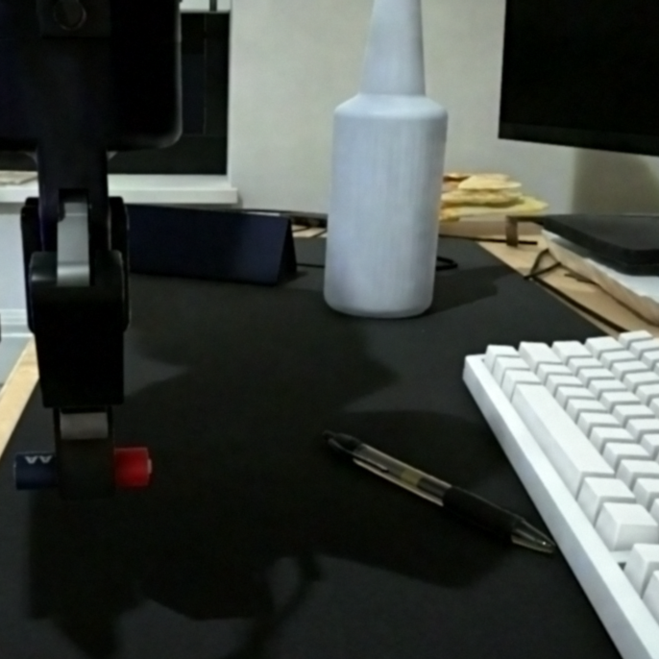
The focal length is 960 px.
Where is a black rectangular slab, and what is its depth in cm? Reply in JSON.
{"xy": [595, 236], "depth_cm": 84.2}
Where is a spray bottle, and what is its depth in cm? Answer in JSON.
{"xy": [389, 195], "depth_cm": 70.8}
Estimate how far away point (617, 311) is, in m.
0.79
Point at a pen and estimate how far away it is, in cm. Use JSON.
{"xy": [476, 510], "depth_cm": 41.4}
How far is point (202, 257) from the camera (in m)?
0.86
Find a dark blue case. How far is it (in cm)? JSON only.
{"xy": [172, 233], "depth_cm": 88.1}
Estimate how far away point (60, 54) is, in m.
0.29
